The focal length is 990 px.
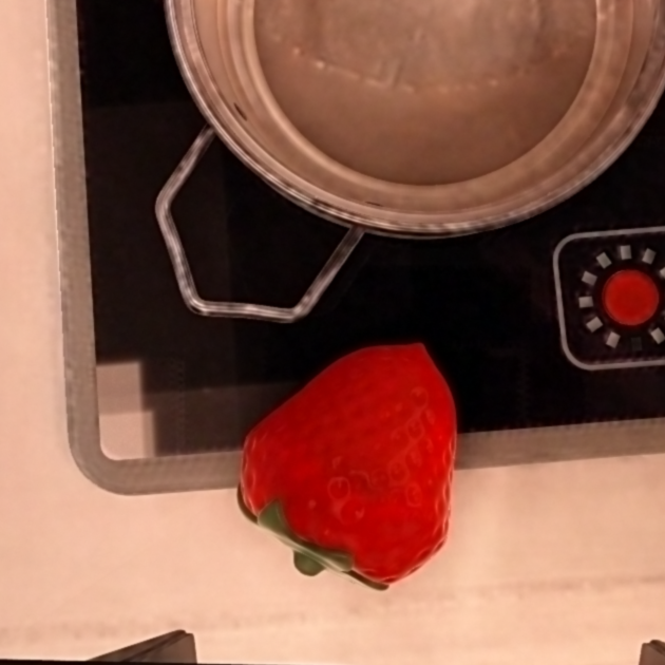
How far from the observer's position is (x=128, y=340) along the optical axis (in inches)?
8.69

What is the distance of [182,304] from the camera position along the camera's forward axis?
0.22 metres

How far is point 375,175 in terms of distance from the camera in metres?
0.21

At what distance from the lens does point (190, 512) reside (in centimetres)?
22.5

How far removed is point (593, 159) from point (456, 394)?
6.0 centimetres

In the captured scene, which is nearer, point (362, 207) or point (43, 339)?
point (362, 207)

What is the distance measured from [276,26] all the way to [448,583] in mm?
126

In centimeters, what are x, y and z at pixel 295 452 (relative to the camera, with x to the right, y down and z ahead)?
(-0.6, 2.1, 18.1)

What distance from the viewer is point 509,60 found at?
0.21 meters

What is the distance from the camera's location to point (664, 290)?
0.687 feet

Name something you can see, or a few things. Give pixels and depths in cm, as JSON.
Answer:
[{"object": "red strawberry", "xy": [331, 504], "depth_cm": 17.8}, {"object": "silver metal pot", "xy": [414, 80], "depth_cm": 21.1}]

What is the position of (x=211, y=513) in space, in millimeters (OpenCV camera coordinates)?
(-26, 38, 225)

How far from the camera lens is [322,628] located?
0.22m

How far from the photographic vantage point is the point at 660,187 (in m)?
0.21

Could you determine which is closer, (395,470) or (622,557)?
(395,470)

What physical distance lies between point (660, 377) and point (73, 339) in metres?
0.13
